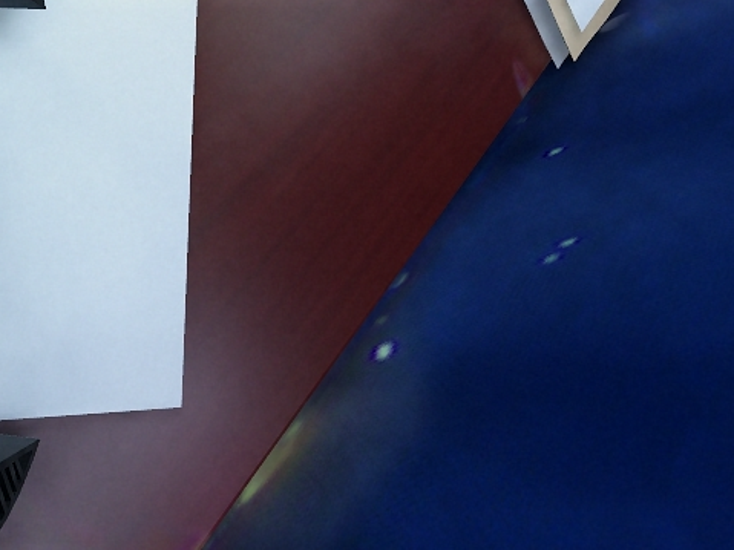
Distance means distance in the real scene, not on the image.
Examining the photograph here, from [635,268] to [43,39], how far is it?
0.16 m

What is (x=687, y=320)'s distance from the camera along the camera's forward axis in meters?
0.15

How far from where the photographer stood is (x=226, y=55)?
0.20m

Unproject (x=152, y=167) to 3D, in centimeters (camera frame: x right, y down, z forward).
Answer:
(-5.9, -3.0, 18.5)

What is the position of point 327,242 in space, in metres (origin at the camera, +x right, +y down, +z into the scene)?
(-0.013, -0.011, 0.226)

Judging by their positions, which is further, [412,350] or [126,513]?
[412,350]

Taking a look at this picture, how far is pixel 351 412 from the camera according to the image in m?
0.20

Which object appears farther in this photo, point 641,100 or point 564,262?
point 641,100

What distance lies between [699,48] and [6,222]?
9.40 inches

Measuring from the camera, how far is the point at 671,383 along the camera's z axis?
0.14m

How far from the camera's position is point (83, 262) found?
0.17m

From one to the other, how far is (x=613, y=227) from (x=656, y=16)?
0.15m

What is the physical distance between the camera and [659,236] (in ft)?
0.60

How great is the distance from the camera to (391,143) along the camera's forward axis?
0.25 m

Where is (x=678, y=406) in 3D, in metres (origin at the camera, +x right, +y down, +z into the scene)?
(0.061, 0.026, 0.137)

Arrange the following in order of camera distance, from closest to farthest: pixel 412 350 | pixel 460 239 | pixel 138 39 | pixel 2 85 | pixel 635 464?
1. pixel 635 464
2. pixel 2 85
3. pixel 138 39
4. pixel 412 350
5. pixel 460 239

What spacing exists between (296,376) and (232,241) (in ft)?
0.16

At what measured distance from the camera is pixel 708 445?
127 millimetres

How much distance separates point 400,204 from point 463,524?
0.423ft

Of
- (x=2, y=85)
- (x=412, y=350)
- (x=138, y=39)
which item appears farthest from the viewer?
(x=412, y=350)

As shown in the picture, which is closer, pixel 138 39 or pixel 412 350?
pixel 138 39

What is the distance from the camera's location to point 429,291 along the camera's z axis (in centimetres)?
22.8

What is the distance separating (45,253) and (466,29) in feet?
0.62
